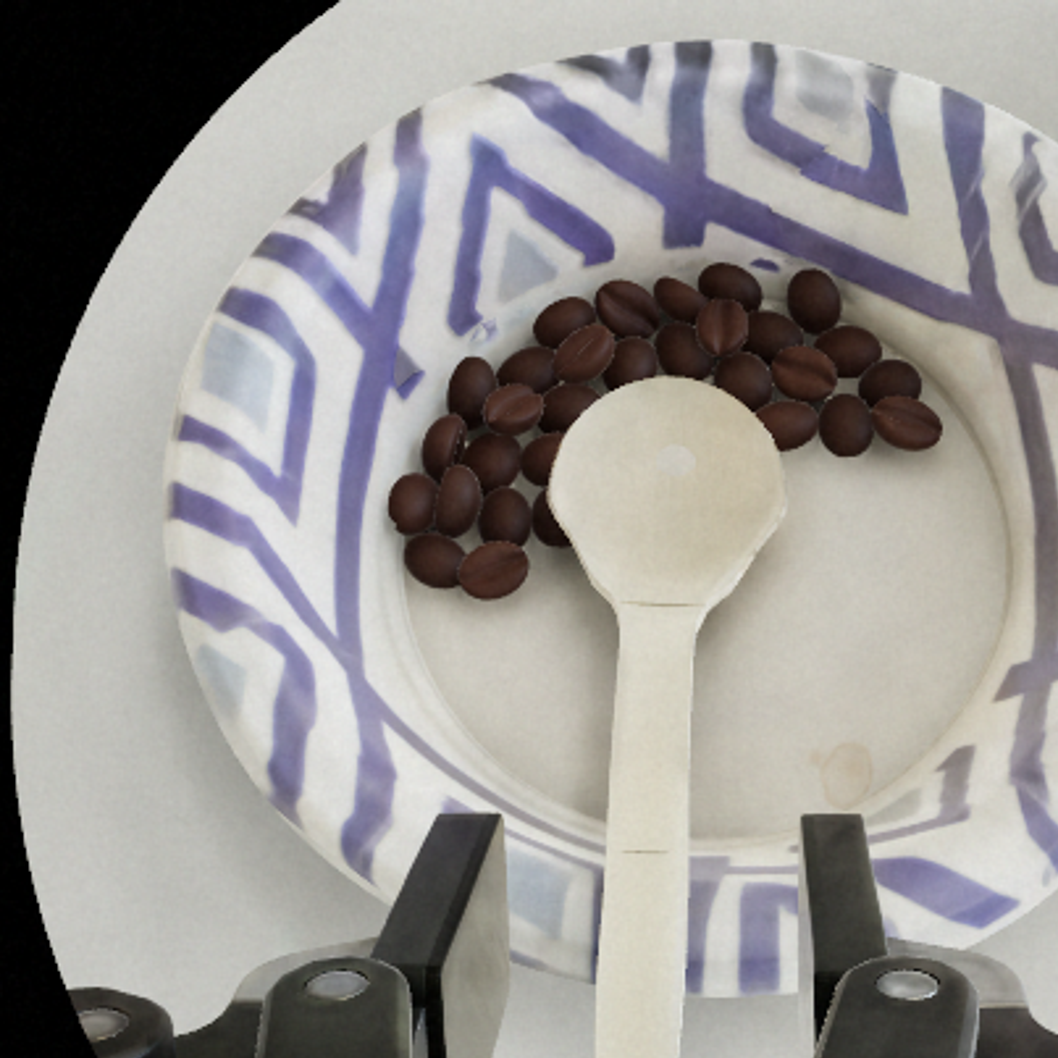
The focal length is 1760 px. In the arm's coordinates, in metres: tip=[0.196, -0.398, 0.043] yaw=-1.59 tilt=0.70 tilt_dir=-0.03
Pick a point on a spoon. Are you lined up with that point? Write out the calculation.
Spoon: at (678, 565)
Where the gripper would land, going straight down: (660, 948)
Offset right in the image ≈ 0.000 m
Offset up in the image ≈ 0.067 m
Image right, in the arm's axes = (cos(yaw), sin(yaw)) = (cos(-1.59), sin(-1.59)) = (-0.019, -1.000)
Image up, in the arm's axes = (-sin(yaw), cos(yaw)) = (1.000, -0.019)
Move = offset right × image right + offset up × image up = 0.000 × (-0.019, -1.000) + 0.067 × (1.000, -0.019) = (0.067, -0.001) m
New position = tip + move = (0.196, -0.398) + (0.067, -0.001) = (0.263, -0.399) m
Length of the move = √(0.067² + (-0.001)²) = 0.067 m
Lined up (within 0.02 m)? 0.067 ≥ 0.02, so no
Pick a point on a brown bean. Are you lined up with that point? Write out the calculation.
Brown bean: at (410, 489)
Where the gripper would land, going straight down: (660, 948)
Offset right in the image ≈ -0.043 m
Offset up in the image ≈ 0.079 m
Image right, in the arm's axes = (cos(yaw), sin(yaw)) = (cos(-1.59), sin(-1.59)) = (-0.019, -1.000)
Image up, in the arm's axes = (-sin(yaw), cos(yaw)) = (1.000, -0.019)
Move = offset right × image right + offset up × image up = -0.043 × (-0.019, -1.000) + 0.079 × (1.000, -0.019) = (0.080, 0.041) m
New position = tip + move = (0.196, -0.398) + (0.080, 0.041) = (0.276, -0.357) m
Length of the move = √(0.080² + 0.041²) = 0.090 m
Lined up (within 0.02 m)? 0.090 ≥ 0.02, so no
